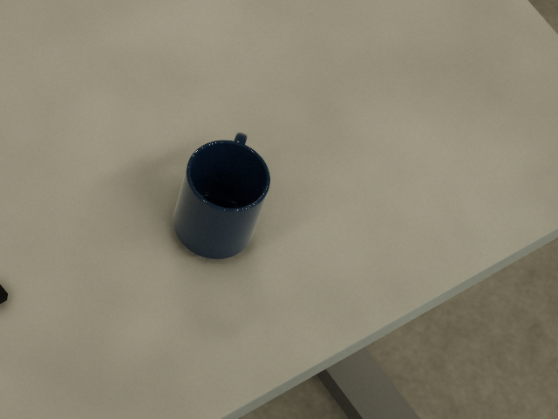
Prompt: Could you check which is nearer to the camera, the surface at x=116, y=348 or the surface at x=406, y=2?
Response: the surface at x=116, y=348

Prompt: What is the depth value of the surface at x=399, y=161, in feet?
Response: around 6.4 feet

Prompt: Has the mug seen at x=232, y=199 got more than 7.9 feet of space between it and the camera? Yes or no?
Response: no

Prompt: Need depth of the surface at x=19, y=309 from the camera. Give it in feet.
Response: around 5.8 feet

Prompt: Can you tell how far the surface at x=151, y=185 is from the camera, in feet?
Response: around 6.1 feet

